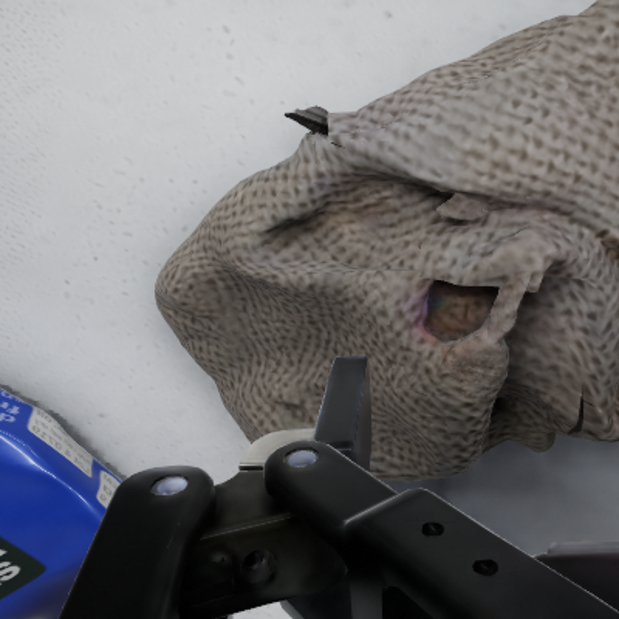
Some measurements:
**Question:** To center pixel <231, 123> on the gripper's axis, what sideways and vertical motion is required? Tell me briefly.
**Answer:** Jog 10 centimeters to the left and 4 centimeters up.

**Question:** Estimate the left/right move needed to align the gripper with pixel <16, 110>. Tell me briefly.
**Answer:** 18 centimeters to the left, approximately.

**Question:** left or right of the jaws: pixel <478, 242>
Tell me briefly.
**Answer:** It's left for pixel <478, 242>.

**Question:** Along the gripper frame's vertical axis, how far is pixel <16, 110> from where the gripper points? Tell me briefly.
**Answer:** Just 5 centimeters up.

